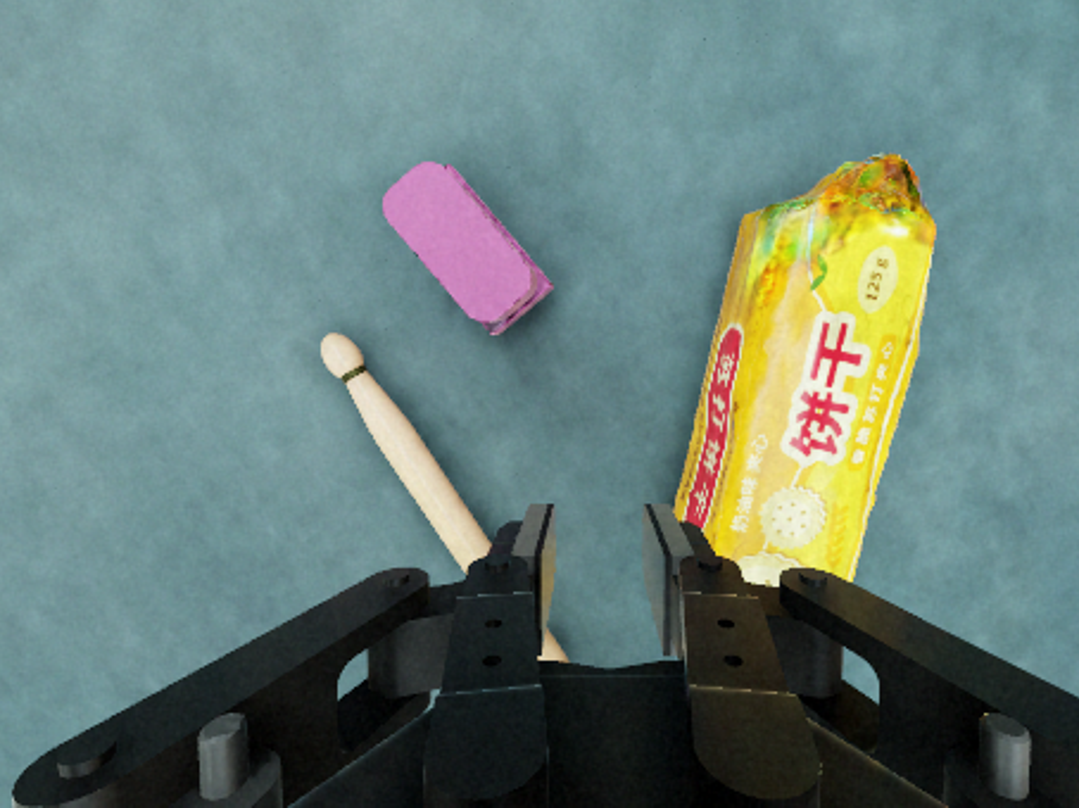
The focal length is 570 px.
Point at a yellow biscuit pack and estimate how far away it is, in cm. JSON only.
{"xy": [852, 295], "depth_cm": 18.5}
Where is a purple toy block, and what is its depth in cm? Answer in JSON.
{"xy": [486, 250], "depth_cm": 20.0}
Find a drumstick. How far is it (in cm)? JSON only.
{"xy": [381, 421], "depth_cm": 23.0}
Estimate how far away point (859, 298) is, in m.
0.18
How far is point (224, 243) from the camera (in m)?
0.24
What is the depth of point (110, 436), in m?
0.25
